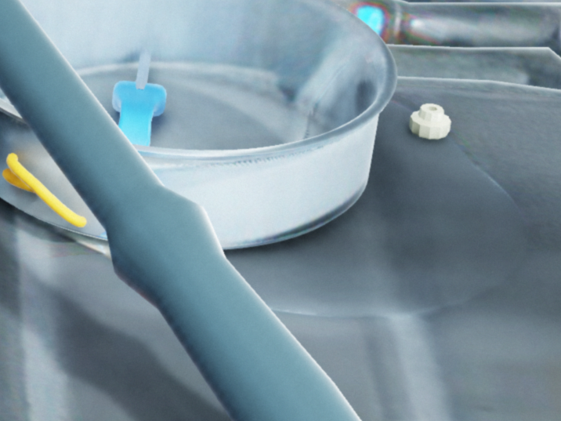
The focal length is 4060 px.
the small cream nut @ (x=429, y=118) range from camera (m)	1.5
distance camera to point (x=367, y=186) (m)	1.4
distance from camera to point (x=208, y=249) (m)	1.2
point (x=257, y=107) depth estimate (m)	1.5
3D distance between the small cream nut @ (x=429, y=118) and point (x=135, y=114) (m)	0.1
